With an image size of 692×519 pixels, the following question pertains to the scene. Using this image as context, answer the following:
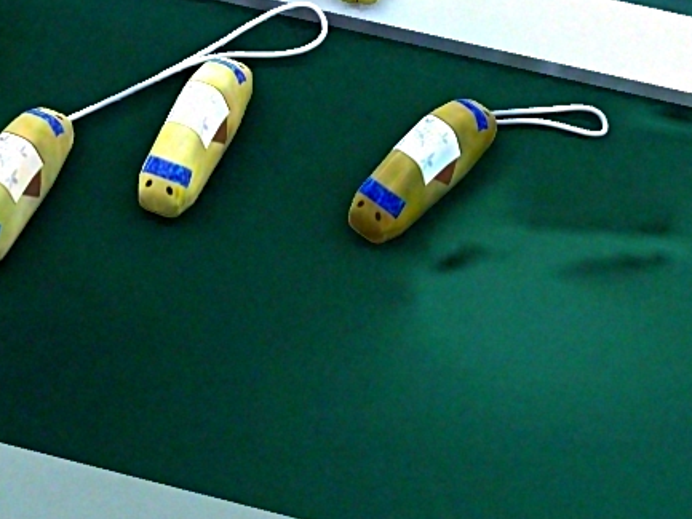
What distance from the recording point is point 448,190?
1.014 meters

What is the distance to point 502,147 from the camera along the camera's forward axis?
3.396 ft

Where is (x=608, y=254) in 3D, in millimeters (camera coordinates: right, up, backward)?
(123, 2, -1001)

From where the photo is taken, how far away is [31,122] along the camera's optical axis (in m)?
0.994

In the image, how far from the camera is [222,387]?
3.131ft

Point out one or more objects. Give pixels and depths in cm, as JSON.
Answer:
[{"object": "yellow toy", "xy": [417, 186], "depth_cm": 99.1}, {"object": "white rail", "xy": [513, 7], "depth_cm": 107.3}]

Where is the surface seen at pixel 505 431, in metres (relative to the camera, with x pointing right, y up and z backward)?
(0.071, -0.076, -0.946)

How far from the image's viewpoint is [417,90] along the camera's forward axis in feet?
3.456

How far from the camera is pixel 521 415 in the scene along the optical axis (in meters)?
0.951

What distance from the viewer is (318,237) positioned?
1.002m

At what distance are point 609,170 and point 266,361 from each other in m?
0.198

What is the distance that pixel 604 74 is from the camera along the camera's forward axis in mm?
1051
